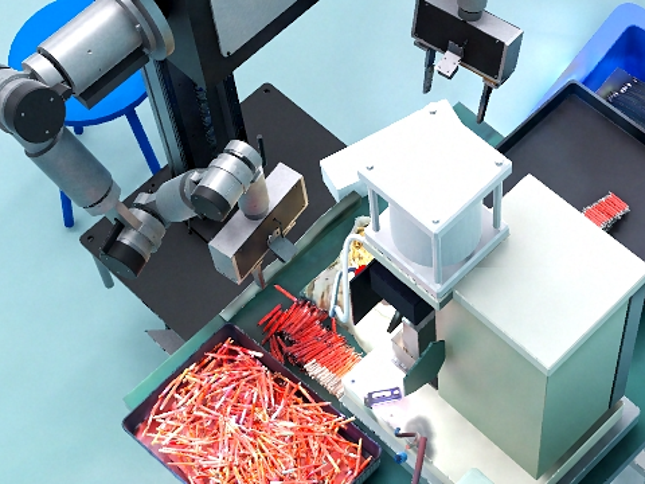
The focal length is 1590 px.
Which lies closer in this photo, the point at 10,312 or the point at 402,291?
the point at 402,291

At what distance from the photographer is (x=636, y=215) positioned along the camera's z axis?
243.3cm

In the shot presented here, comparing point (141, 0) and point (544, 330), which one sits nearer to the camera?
point (544, 330)

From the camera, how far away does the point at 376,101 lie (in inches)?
138.53

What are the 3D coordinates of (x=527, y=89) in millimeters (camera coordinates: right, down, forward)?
(451, -336, 3503)

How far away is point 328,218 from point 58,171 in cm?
48.7

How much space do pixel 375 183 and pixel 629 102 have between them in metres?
1.461

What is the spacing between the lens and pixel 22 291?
335.2cm

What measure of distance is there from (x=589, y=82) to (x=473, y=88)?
37.3 cm

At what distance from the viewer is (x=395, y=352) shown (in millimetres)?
2263

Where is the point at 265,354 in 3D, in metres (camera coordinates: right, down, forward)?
(-0.085, 0.167, 2.364)

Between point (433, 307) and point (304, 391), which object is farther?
point (304, 391)

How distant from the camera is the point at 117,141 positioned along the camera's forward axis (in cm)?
352.1

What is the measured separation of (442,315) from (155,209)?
485mm

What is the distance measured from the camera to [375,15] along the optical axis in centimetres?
363.6

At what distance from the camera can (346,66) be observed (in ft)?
11.719

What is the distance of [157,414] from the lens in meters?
2.367

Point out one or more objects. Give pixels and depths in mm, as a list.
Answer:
- crimping machine (488, 303): 1914 mm
